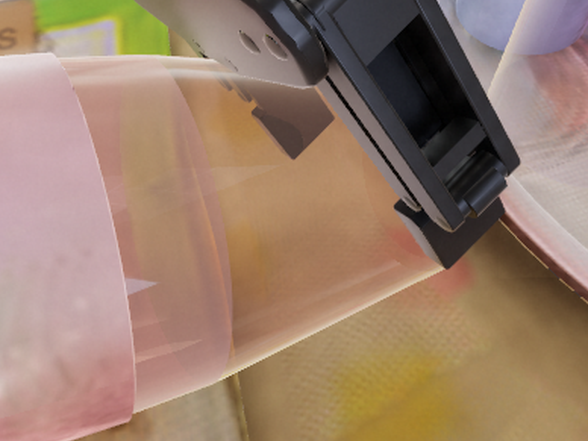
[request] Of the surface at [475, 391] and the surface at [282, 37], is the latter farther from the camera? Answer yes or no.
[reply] No
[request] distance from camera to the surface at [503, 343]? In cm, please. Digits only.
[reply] 17.2
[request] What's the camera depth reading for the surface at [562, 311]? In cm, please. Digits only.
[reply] 17.8
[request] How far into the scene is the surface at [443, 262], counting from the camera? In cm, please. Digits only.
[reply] 12.6
